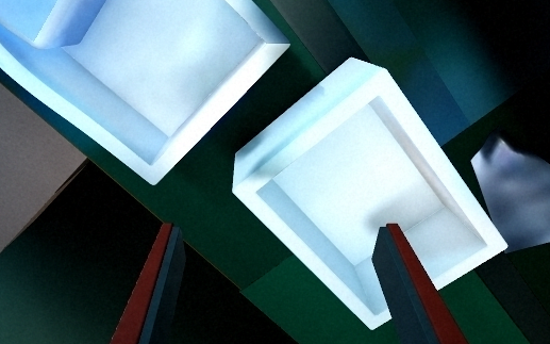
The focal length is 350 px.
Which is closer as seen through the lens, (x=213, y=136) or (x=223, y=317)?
(x=213, y=136)

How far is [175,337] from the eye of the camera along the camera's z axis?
1577 mm

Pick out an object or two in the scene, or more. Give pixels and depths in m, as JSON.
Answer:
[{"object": "empty white box", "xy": [309, 189], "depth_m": 0.473}]

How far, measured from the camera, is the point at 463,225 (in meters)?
0.456

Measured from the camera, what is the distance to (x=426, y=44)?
42.8 cm

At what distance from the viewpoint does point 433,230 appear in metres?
0.481

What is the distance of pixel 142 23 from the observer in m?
0.375

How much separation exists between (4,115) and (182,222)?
0.578 metres

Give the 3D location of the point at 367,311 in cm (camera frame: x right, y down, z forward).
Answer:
(11.2, 17.0, 43.9)

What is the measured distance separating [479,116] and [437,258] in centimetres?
19.1

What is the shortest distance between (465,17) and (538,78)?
5.13 inches

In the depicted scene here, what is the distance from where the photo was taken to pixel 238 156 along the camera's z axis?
17.27 inches

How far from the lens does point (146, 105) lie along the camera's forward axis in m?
0.410

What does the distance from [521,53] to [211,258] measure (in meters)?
0.488

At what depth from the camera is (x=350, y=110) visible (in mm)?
336

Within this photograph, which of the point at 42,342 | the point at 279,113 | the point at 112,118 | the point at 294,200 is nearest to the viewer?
the point at 112,118

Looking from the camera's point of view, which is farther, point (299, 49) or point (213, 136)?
point (213, 136)

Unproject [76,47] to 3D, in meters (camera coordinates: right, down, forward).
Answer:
(-0.221, -0.138, 0.378)
